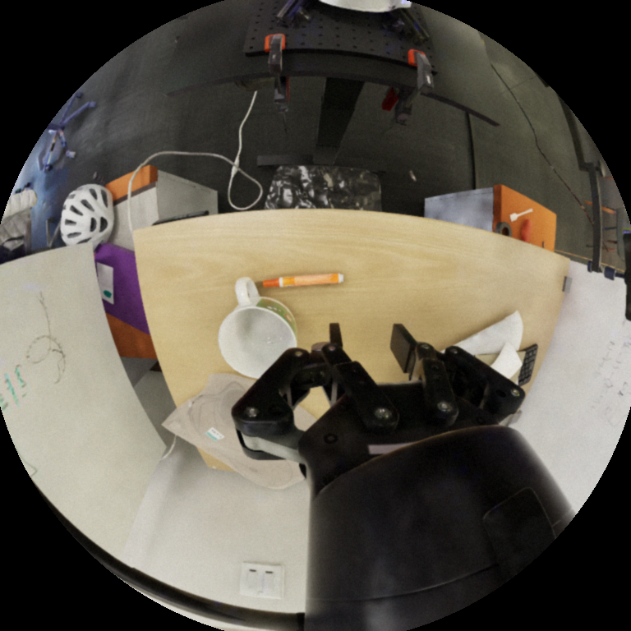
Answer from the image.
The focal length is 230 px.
<question>Which lies at the greater depth: the white helmet at column 90, row 209 or the card at column 108, row 278?
A: the card
B: the white helmet</question>
<answer>A</answer>
<question>The white napkin at column 504, row 366 is how far from the white helmet at column 90, row 209?
A: 44.6 inches
B: 13.6 inches
C: 24.6 inches
D: 80.9 inches</question>
<answer>A</answer>
<question>In this picture, how far from the camera is point column 231, row 231?
A: 13.4 inches
B: 21.5 inches</question>
<answer>A</answer>
<question>Point column 508, row 326 vs point column 384, row 556: how much deeper into the scene is the first?
A: 14.9 inches
B: 3.0 inches
C: 5.1 inches
D: 8.7 inches</question>
<answer>A</answer>
<question>whats closer to the camera point column 472, row 371 or the white napkin at column 504, row 366
A: point column 472, row 371
B: the white napkin at column 504, row 366</question>
<answer>A</answer>
<question>Need depth of point column 504, row 240 from the camera.
A: 3.1 inches
B: 13.9 inches
C: 6.6 inches
D: 29.5 inches</question>
<answer>B</answer>
<question>Work out how far point column 89, row 349 is from the camera's viewpoint.
A: 20.1 inches
B: 13.7 inches</question>
<answer>B</answer>
<question>In this picture, how far from the camera is point column 325, row 223?
A: 7.0 inches
B: 13.5 inches
C: 26.2 inches</question>
<answer>B</answer>
